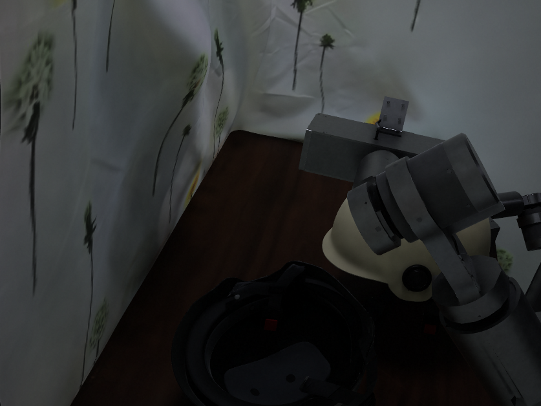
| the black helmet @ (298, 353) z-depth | 91 centimetres |
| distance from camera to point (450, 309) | 52 centimetres |
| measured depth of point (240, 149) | 145 centimetres |
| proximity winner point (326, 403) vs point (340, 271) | Point (326, 403) |
